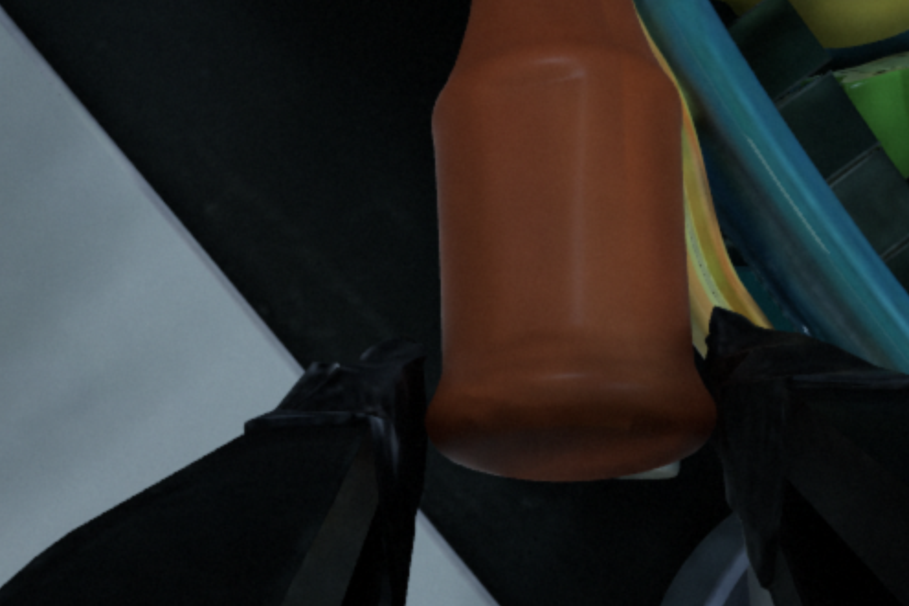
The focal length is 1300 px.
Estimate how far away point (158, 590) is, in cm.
8.4
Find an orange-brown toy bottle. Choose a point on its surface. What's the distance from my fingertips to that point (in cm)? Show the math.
Where the fingertips would meet: at (556, 340), depth ≈ 14.9 cm
Orange-brown toy bottle: at (584, 215), depth ≈ 13.4 cm
Forward = object depth − fingertip depth = 13.4 − 14.9 = -1.5 cm
Right of the fingertips ≈ 0.1 cm
Down from the fingertips ≈ -1.4 cm
Distance = √(forward² + right² + down²) = √((-1.5)² + 0.1² + (-1.4)²) = 2.1 cm
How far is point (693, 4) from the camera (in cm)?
21.6
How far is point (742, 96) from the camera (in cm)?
21.6
